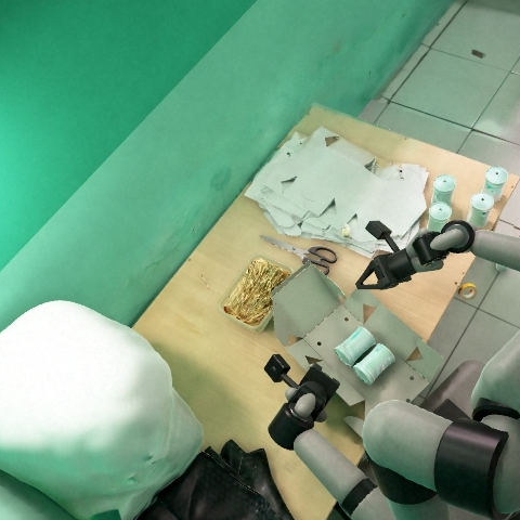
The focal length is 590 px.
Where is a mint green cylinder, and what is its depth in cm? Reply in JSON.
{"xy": [380, 361], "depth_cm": 125.2}
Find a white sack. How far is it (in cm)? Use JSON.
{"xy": [132, 437], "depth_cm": 93.7}
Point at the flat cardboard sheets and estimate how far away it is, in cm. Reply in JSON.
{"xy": [335, 176], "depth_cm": 155.9}
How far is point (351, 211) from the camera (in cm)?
149.2
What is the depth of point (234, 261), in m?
1.494
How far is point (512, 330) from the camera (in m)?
1.607
